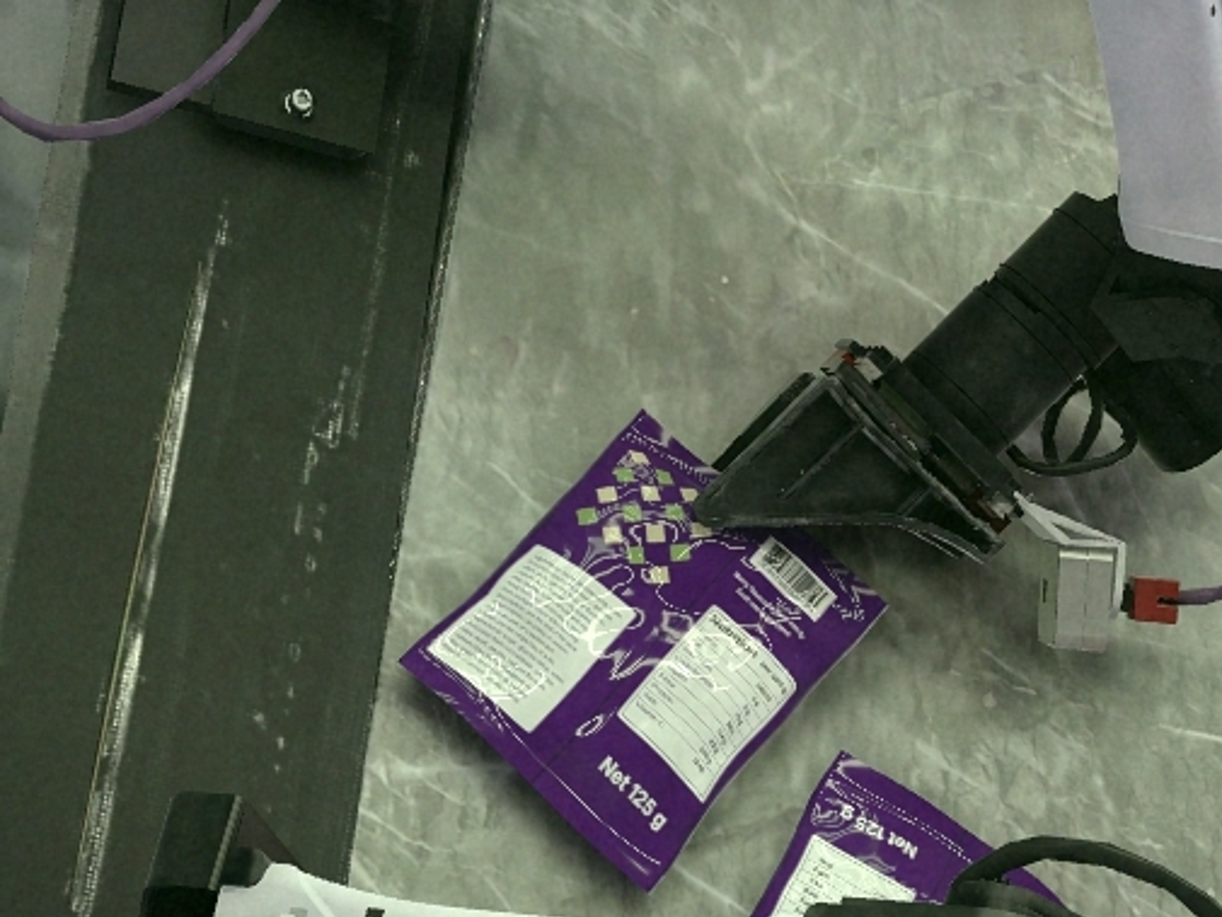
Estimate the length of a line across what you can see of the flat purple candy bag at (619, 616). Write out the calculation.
Actual span ~ 12.7 cm
Opposite edges: (527, 534), (763, 744)
Span in the image = sqrt((763 - 527)**2 + (744 - 534)**2) = 316 px
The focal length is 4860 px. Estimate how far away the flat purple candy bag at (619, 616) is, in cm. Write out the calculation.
Depth = focal length * actual span / span in the image = 4860 * 12.7 / 316 = 195.3 cm
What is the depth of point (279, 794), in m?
1.888
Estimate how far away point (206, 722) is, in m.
1.889
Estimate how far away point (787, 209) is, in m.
2.074
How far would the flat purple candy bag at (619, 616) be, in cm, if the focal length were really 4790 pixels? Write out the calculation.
Depth = focal length * actual span / span in the image = 4790 * 12.7 / 316 = 192.5 cm
